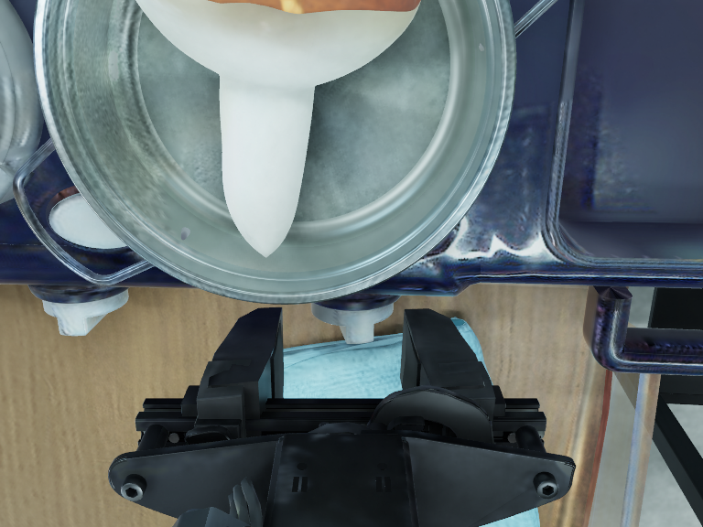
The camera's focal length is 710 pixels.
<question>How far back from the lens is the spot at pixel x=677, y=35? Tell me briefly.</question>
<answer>The depth of the spot at pixel x=677, y=35 is 0.211 m.</answer>
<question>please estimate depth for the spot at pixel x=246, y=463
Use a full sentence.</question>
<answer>From the viewpoint of this photo, the spot at pixel x=246, y=463 is 0.158 m away.</answer>
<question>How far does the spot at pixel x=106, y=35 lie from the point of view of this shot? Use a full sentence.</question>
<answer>The camera is separated from the spot at pixel x=106, y=35 by 0.171 m.</answer>
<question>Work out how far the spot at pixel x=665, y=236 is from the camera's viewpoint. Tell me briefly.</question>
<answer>The depth of the spot at pixel x=665, y=236 is 0.217 m.</answer>
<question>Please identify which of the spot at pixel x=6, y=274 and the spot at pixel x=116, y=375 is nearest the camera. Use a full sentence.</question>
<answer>Between the spot at pixel x=6, y=274 and the spot at pixel x=116, y=375, the one closer to the camera is the spot at pixel x=6, y=274.</answer>
